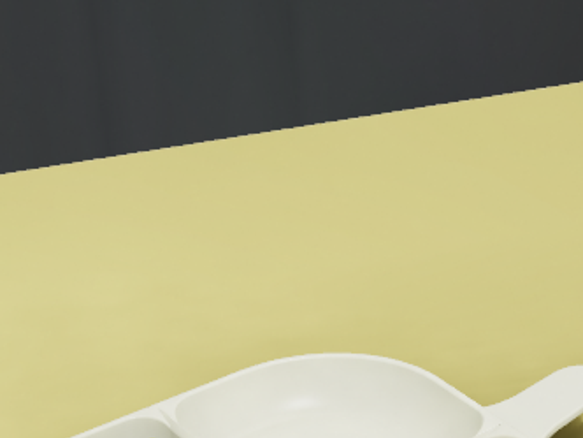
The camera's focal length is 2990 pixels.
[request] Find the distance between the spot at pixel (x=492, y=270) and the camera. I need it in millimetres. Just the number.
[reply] 1070
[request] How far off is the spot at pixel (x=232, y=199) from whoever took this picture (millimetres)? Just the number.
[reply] 1136
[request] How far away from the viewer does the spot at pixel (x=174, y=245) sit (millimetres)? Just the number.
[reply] 1106
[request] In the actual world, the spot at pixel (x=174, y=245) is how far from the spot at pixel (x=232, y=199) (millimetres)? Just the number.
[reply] 40
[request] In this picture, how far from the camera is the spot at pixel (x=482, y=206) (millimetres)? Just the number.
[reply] 1114
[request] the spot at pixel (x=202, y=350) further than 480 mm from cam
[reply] Yes.
